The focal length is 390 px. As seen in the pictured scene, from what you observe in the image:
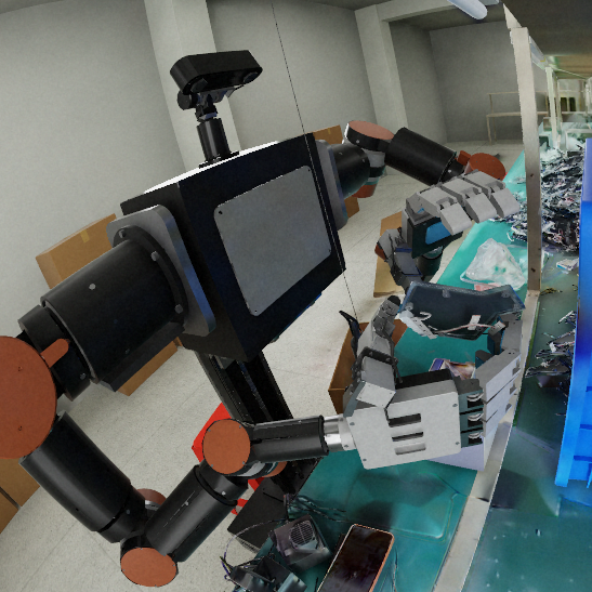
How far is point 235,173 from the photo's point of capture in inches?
21.10

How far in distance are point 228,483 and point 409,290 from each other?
322mm

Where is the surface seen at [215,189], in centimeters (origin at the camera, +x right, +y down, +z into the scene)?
(-11.4, -14.3, 51.3)

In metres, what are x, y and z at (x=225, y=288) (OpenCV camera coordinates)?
(-0.099, -0.011, 0.538)

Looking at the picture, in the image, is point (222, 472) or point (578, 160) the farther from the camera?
point (578, 160)

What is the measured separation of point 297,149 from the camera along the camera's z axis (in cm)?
63.2

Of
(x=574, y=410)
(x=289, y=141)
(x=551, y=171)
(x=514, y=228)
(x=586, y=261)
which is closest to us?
(x=586, y=261)

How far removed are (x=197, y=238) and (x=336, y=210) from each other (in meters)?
0.338

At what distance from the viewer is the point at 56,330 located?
38.9 centimetres

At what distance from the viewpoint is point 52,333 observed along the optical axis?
1.261 ft

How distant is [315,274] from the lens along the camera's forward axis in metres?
0.695

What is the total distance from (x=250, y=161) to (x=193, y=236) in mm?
147

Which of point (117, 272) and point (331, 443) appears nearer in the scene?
point (331, 443)

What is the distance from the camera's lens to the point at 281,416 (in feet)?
3.443

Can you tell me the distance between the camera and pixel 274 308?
617 millimetres

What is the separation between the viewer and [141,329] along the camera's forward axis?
18.55 inches

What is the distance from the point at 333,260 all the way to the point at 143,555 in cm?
60.0
